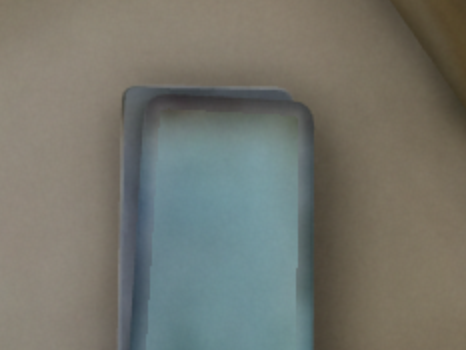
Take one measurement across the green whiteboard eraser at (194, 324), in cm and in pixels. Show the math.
Actual size ≈ 4.5 cm
Endpoints: (118, 324), (314, 324)
Size in the image = 314 - 118 = 196 px
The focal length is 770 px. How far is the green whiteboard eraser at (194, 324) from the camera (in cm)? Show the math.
Distance = focal length * actual size / size in the image = 770 * 4.5 / 196 = 17.7 cm
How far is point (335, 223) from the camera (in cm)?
20.6
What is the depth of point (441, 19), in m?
0.188
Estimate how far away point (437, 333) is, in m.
0.201
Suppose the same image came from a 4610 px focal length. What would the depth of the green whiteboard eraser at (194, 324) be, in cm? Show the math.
Distance = focal length * actual size / size in the image = 4610 * 4.5 / 196 = 105.8 cm
